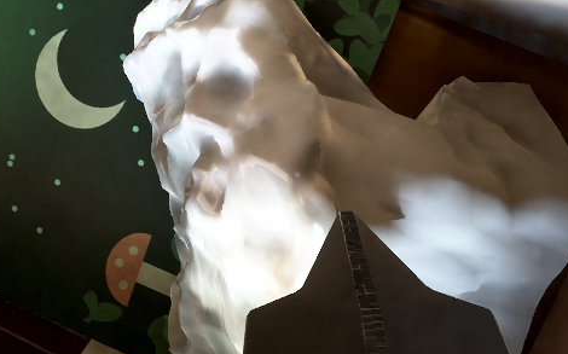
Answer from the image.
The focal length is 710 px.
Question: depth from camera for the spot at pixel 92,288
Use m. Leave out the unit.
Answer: 0.337

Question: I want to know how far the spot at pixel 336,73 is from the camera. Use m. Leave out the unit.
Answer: 0.242

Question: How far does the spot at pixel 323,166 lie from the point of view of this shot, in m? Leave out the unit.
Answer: 0.208

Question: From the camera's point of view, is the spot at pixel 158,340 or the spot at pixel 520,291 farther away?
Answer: spot at pixel 158,340

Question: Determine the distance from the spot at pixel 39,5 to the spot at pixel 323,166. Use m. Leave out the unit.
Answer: 0.180

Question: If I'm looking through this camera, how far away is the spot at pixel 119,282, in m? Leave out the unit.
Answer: 0.334

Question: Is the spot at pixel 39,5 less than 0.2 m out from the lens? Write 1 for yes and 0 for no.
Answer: 0

